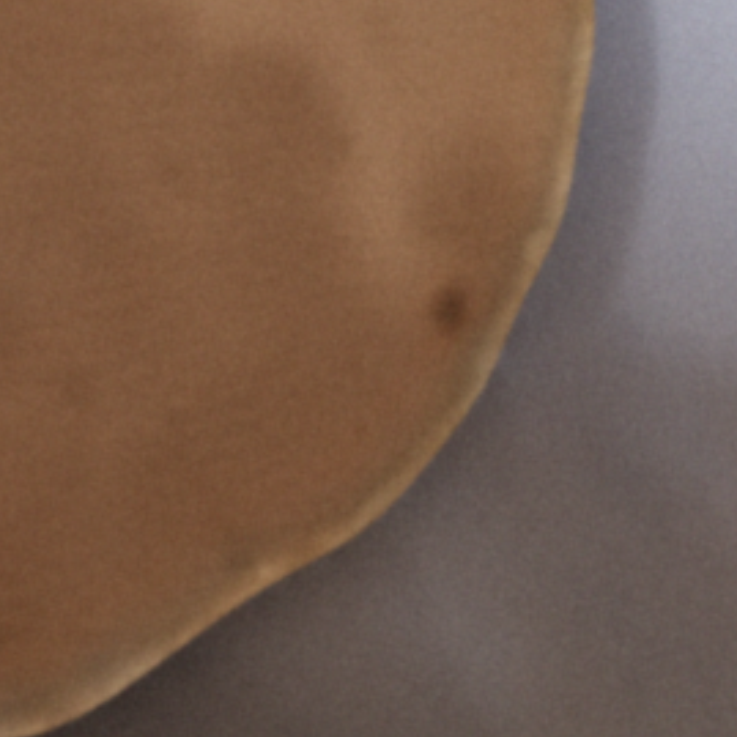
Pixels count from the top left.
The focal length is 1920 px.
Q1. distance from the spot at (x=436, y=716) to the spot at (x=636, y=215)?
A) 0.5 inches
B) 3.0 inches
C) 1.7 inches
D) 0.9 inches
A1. B

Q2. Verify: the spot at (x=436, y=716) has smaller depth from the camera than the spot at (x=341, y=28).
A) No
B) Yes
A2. A

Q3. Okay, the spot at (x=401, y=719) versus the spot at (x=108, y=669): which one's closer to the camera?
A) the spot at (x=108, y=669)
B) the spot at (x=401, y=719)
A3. A

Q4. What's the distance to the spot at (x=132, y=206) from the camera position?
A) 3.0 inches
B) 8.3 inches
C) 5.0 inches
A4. B

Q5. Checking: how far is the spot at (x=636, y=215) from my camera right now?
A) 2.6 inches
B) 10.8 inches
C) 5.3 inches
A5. B

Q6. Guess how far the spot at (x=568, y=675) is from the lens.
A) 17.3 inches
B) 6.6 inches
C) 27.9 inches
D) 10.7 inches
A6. D

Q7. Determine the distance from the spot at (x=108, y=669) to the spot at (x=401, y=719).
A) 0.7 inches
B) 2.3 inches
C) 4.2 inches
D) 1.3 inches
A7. B

